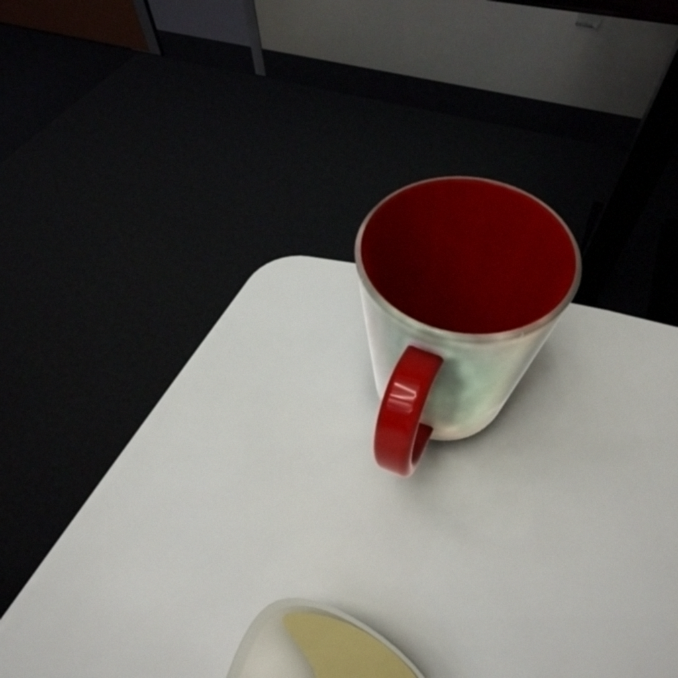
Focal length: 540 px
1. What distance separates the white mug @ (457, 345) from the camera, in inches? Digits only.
7.8
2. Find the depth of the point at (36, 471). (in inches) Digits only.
41.9
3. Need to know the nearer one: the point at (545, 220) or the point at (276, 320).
point at (545, 220)
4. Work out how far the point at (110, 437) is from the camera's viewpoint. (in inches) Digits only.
43.2
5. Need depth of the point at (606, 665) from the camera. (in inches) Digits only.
9.0
